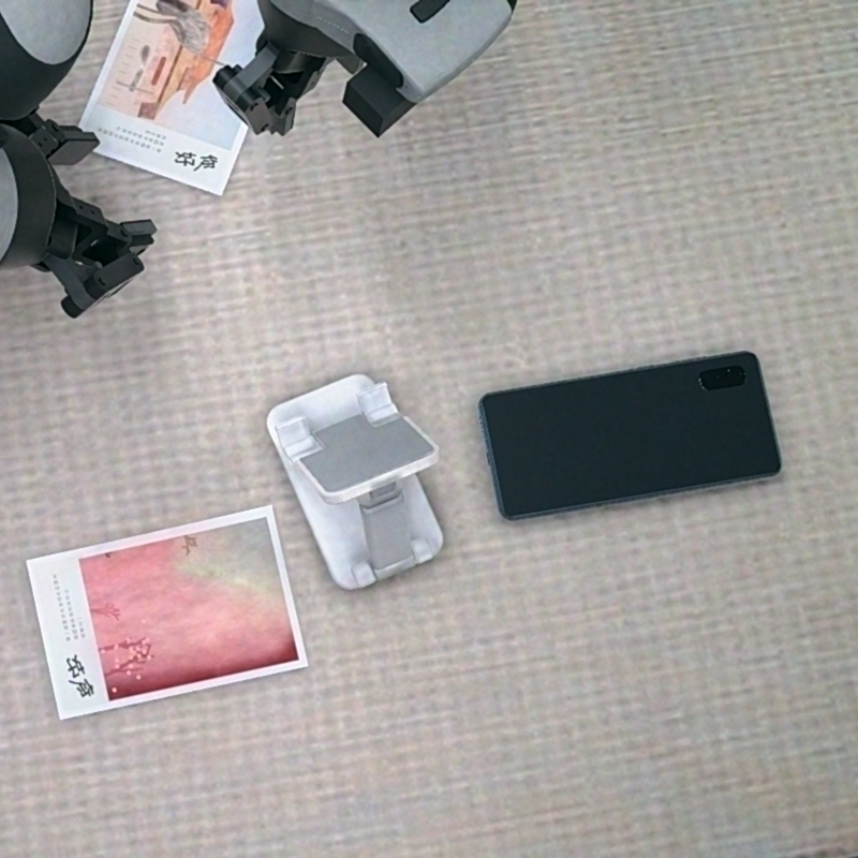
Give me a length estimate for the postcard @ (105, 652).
0.14 m
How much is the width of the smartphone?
0.07 m
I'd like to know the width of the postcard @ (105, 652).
0.09 m
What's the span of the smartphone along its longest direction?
0.16 m
